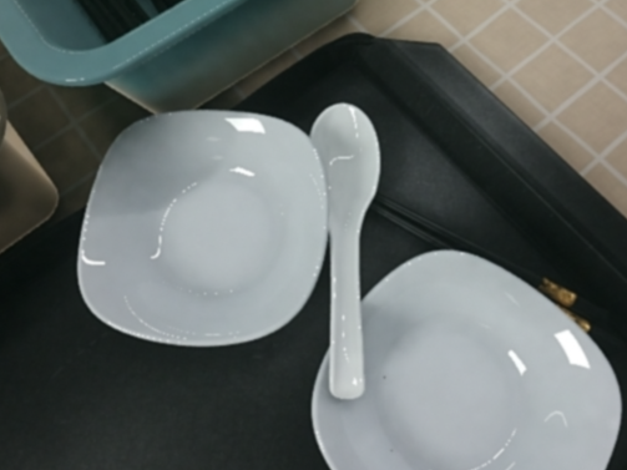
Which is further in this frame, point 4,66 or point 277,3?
point 4,66

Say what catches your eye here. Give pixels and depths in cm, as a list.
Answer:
- white bowl [221, 249]: 22.5 cm
- white spoon [352, 177]: 22.7 cm

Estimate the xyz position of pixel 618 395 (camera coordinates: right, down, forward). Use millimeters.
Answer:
(136, 70, 166)

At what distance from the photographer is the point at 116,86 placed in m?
0.199

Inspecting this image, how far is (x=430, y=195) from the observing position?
229 millimetres

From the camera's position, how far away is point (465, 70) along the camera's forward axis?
0.229 m

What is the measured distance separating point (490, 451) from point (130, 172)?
236 mm

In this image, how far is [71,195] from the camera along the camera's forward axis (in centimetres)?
24.8

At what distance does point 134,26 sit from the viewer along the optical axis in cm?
26.1

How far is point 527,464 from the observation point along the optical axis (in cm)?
17.9

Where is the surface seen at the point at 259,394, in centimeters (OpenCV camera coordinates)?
(-2.7, 8.3, 20.7)

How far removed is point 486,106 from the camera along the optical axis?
0.727 ft

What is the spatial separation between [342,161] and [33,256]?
0.179 m

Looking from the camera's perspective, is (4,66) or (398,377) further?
(4,66)

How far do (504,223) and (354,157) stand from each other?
0.096 meters

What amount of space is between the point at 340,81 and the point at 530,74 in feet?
0.415

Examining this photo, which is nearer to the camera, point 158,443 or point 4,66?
point 158,443

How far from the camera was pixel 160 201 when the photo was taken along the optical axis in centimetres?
23.1
